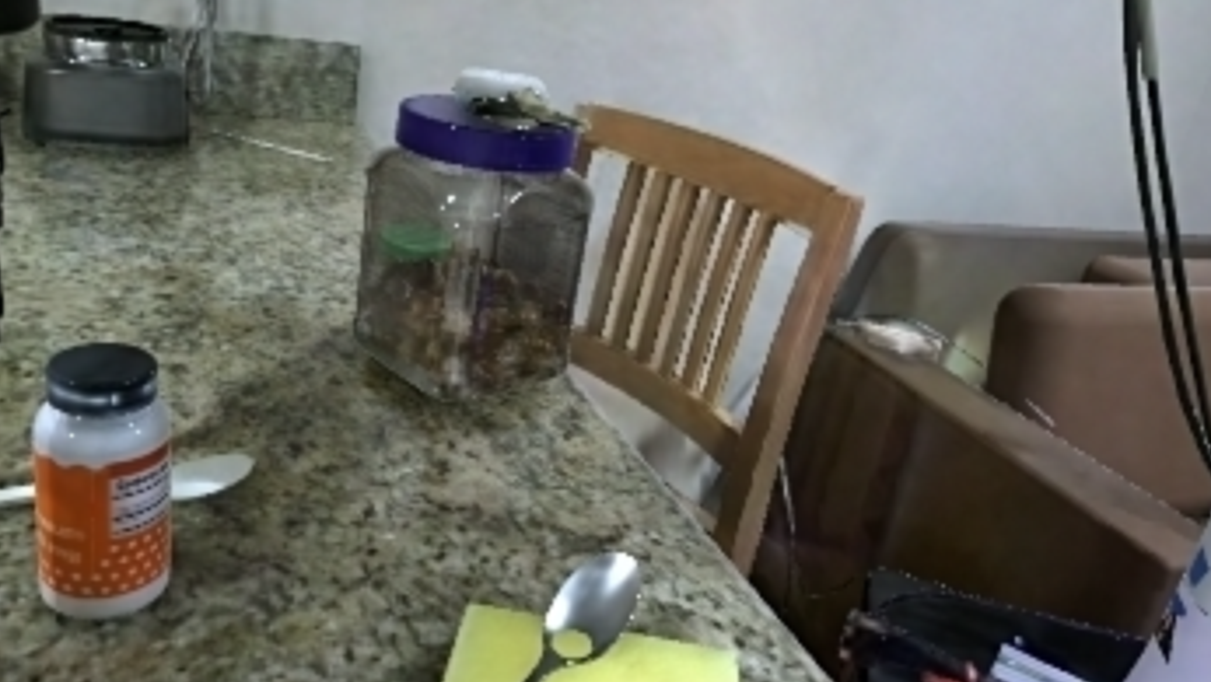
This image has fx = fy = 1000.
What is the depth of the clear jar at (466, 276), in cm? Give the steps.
Actual size ≈ 14.5 cm
Edge pixels: (449, 401), (482, 168)
Size in the image = √((482 - 449)² + (401 - 168)²) = 235 px
Depth = focal length × actual size / size in the image = 1000 × 14.5 / 235 = 61.7 cm
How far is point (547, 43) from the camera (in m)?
1.426
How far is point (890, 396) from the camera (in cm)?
155.1
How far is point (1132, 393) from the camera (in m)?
1.580
